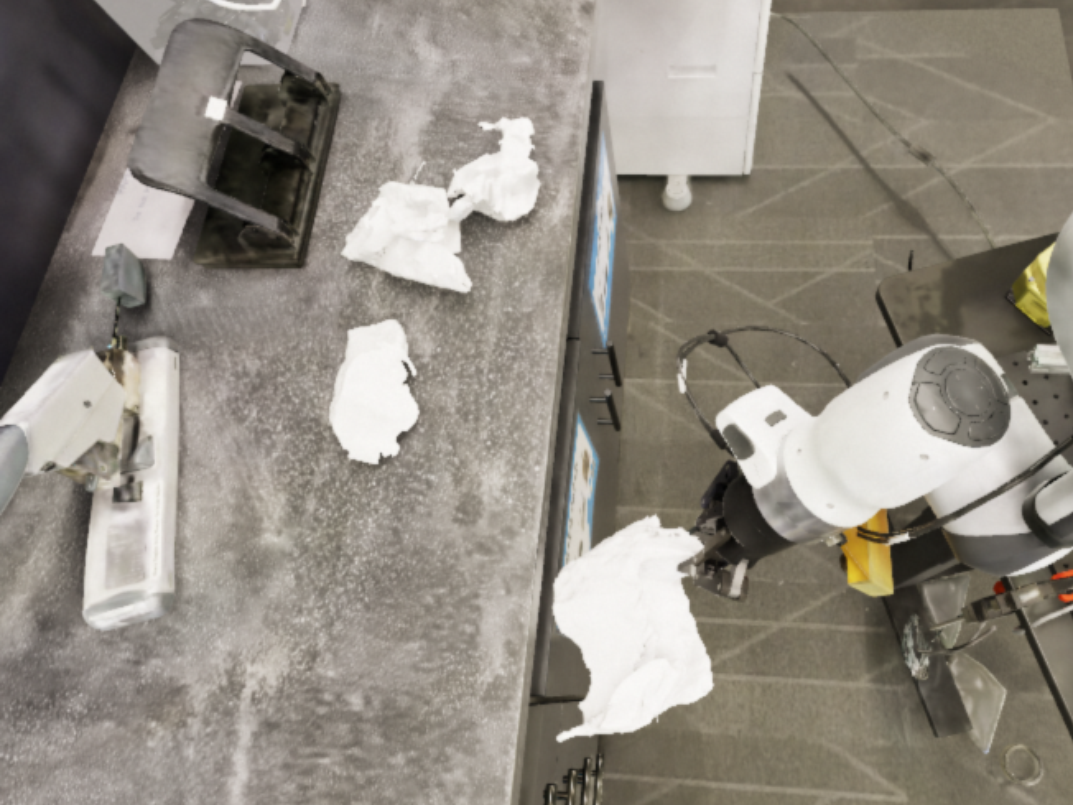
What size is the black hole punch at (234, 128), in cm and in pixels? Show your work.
Real size ≈ 26.9 cm
Opposite edges: (203, 266), (256, 38)
Apparent size = sqrt((256 - 203)^2 + (266 - 38)^2) = 234 px
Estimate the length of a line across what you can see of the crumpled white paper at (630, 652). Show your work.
Real size ≈ 19.4 cm
Opposite edges: (623, 528), (635, 729)
Apparent size = sqrt((635 - 623)^2 + (729 - 528)^2) = 201 px
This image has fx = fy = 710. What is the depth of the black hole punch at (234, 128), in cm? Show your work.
Distance = focal length * real size / apparent size = 710 * 26.9 / 234 = 81.6 cm
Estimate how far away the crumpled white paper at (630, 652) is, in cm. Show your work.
Distance = focal length * real size / apparent size = 710 * 19.4 / 201 = 68.5 cm
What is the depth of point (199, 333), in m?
0.798
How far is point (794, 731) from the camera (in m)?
1.399
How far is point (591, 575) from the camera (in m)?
0.724
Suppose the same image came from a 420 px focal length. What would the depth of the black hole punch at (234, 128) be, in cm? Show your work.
Distance = focal length * real size / apparent size = 420 * 26.9 / 234 = 48.3 cm
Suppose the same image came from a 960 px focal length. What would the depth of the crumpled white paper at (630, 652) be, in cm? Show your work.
Distance = focal length * real size / apparent size = 960 * 19.4 / 201 = 92.7 cm
